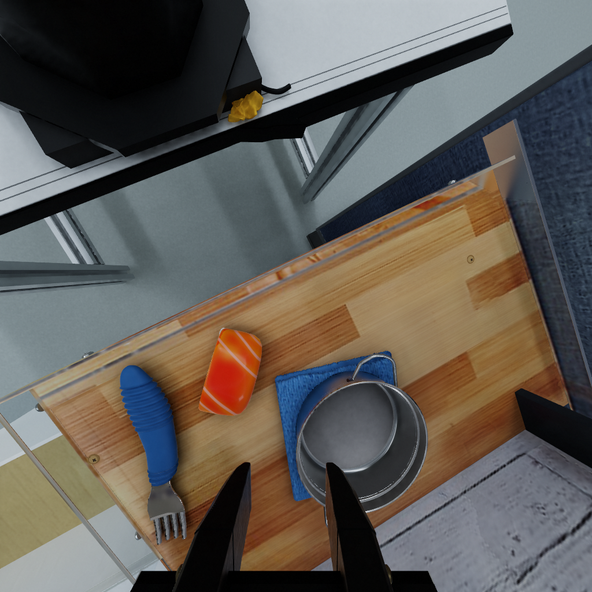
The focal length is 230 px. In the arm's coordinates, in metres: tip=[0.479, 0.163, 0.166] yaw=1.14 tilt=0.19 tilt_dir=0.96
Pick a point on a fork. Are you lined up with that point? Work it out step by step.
Fork: at (159, 455)
Spot straight below the gripper: (274, 404)
Error right in the picture: about -0.083 m
Error up in the picture: about -0.021 m
Picture right, in the arm's axes = (cos(yaw), sin(yaw)) = (cos(1.14), sin(1.14)) = (0.418, 0.909)
Picture up, in the arm's axes = (-sin(yaw), cos(yaw)) = (-0.909, 0.418)
Move = error right * picture right + error up * picture up = -0.083 * (0.418, 0.909) + (-0.021) * (-0.909, 0.418) = (-0.016, -0.084) m
New position = tip + move = (0.479, 0.163) + (-0.016, -0.084) = (0.463, 0.079) m
Distance to move = sqrt((-0.016)^2 + (-0.084)^2) = 0.086 m
Lined up (within 0.02 m)? 0.086 >= 0.02, so no
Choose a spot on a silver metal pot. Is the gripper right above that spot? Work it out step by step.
Silver metal pot: at (367, 426)
Spot straight below the gripper: (274, 404)
Error right in the picture: about 0.079 m
Error up in the picture: about -0.025 m
Picture right, in the arm's axes = (cos(yaw), sin(yaw)) = (cos(1.14), sin(1.14)) = (0.418, 0.909)
Picture up, in the arm's axes = (-sin(yaw), cos(yaw)) = (-0.909, 0.418)
Move = error right * picture right + error up * picture up = 0.079 * (0.418, 0.909) + (-0.025) * (-0.909, 0.418) = (0.056, 0.061) m
New position = tip + move = (0.479, 0.163) + (0.056, 0.061) = (0.535, 0.224) m
Distance to move = sqrt(0.056^2 + 0.061^2) = 0.083 m
Lined up (within 0.02 m)? 0.083 >= 0.02, so no
